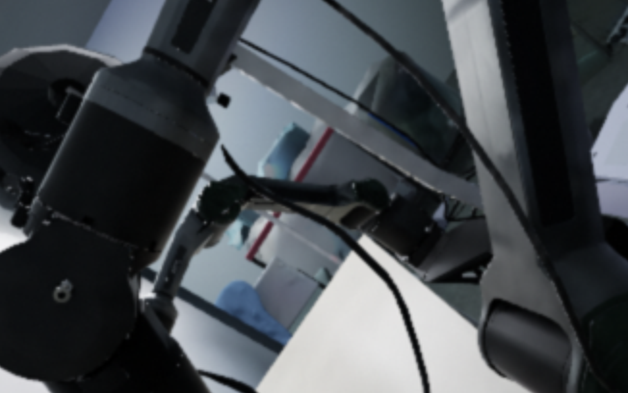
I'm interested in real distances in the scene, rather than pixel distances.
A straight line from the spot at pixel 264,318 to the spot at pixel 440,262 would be 1.535 m long.
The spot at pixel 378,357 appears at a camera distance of 0.805 m.
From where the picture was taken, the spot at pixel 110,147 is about 0.184 m away.
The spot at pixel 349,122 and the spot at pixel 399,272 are 0.493 m apart.
